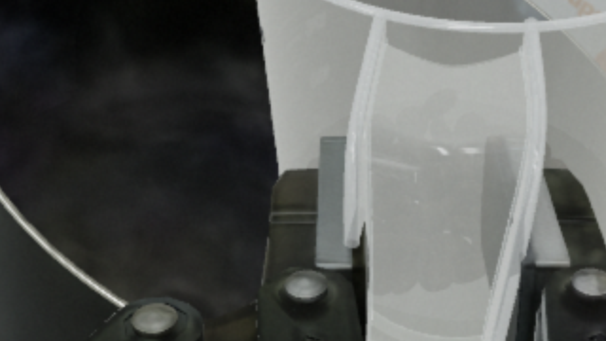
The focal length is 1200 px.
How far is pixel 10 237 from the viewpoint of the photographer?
31.5 cm

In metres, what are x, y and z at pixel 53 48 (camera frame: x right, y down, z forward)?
(-0.099, -0.049, 0.476)

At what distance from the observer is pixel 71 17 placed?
473 millimetres

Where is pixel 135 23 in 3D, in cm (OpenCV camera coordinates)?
(-7.0, -6.1, 49.9)

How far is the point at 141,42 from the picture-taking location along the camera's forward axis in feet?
1.659

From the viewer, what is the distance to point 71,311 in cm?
31.1

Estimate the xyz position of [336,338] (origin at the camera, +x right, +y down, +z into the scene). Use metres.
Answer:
(0.004, 0.020, 0.142)

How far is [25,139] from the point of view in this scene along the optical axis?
0.474 metres

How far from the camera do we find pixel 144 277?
44.6cm

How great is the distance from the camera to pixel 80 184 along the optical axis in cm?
47.0

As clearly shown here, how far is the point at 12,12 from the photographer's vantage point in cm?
43.7

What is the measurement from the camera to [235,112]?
528 millimetres
